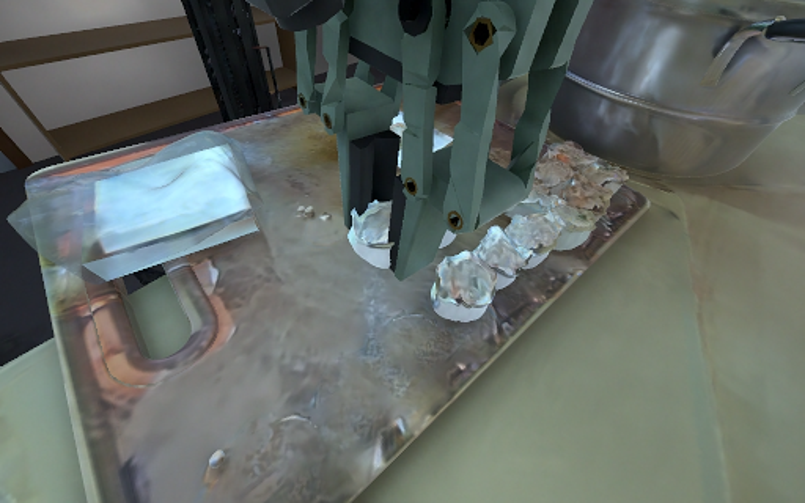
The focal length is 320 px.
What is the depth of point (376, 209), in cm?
15.4
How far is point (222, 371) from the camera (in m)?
0.150
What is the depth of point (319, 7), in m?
0.068
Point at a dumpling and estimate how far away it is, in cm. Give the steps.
Position in the image: (370, 247)
Edge pixels: (368, 204), (373, 265)
Span in pixels = sqrt((373 - 368)^2 + (265 - 204)^2) = 61 px
Real span ≈ 3.0 cm
Distance = focal length * real span / span in pixels = 320 * 3.0 / 61 = 15.7 cm
